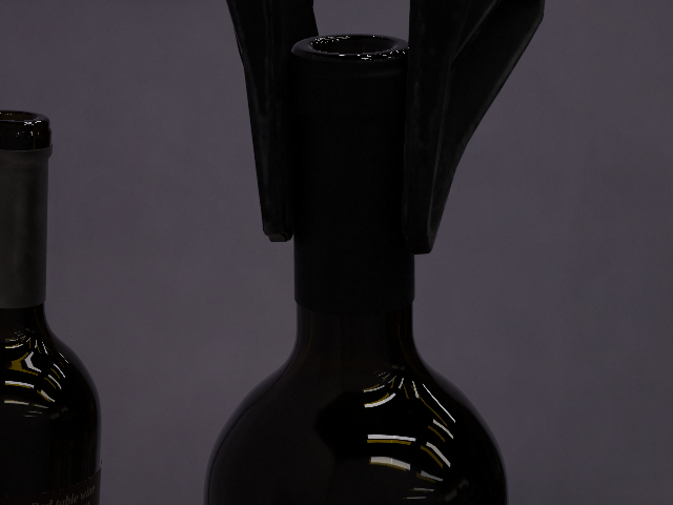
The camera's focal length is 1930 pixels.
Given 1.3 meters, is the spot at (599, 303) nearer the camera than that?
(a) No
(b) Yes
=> b
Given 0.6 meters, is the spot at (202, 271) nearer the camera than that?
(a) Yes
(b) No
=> b
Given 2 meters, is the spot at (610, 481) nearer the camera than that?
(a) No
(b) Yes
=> b
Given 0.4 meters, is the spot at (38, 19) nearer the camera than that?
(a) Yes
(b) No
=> b
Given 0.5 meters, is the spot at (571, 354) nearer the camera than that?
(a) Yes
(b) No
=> b
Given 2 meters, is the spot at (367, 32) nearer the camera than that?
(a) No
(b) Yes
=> b
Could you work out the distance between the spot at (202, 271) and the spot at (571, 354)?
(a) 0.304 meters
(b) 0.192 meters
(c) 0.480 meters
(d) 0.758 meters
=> b
